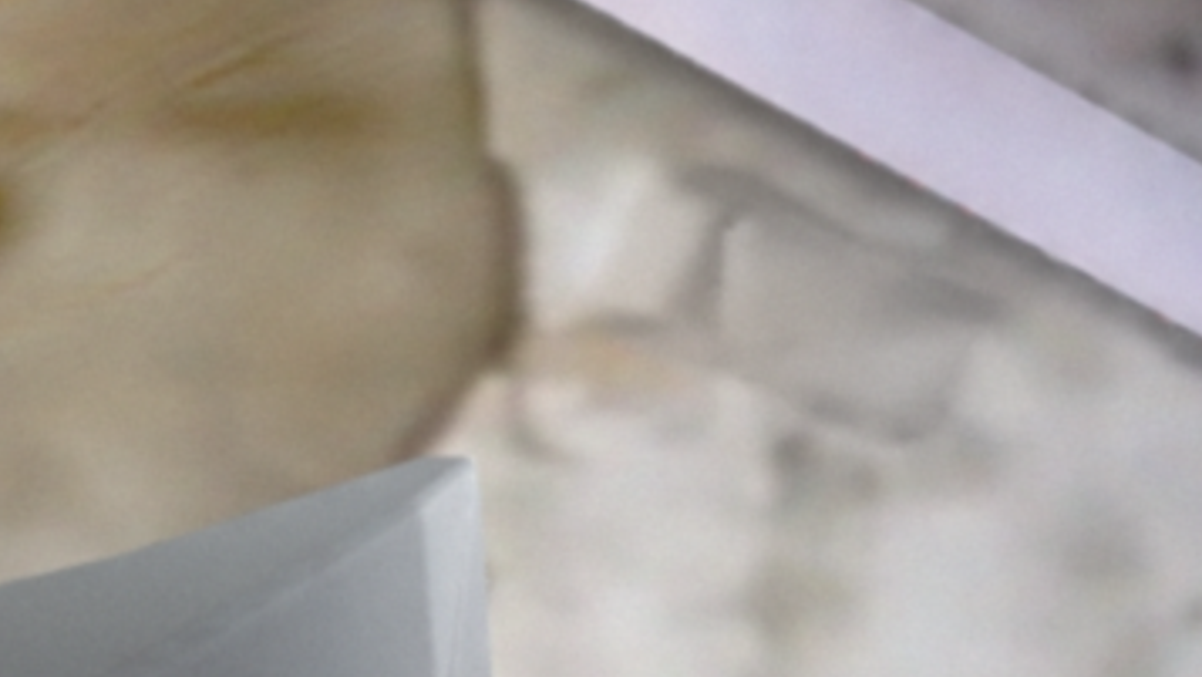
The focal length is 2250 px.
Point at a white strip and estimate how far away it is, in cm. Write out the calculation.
Pixel: (850, 75)
Edge pixels: (939, 198), (1014, 61)
Size in pixels = √((1014 − 939)² + (198 − 61)²) = 156 px
Actual size ≈ 1.8 cm
Depth = focal length × actual size / size in pixels = 2250 × 1.8 / 156 = 26.0 cm
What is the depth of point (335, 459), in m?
0.248
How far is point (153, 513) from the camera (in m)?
0.246
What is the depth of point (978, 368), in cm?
25.1
